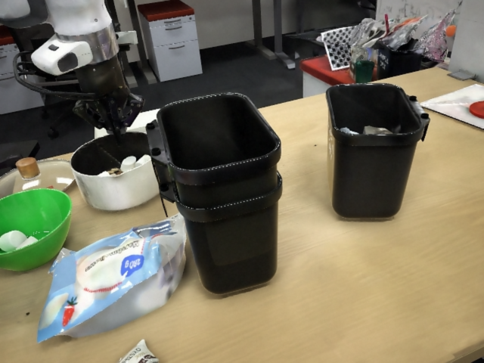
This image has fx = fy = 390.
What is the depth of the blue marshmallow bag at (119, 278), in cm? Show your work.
Physical size ≈ 18.3 cm
Edge pixels: (46, 301), (185, 259)
Size in pixels = √((185 - 46)² + (301 - 259)²) = 145 px
Distance = focal length × physical size / size in pixels = 390 × 18.3 / 145 = 49.2 cm
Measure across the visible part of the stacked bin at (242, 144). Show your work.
Physical size ≈ 14.2 cm
Edge pixels: (152, 162), (278, 137)
Size in pixels = √((278 - 152)² + (162 - 137)²) = 128 px
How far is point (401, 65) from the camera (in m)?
1.388
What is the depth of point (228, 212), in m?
0.432
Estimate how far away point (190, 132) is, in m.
0.570
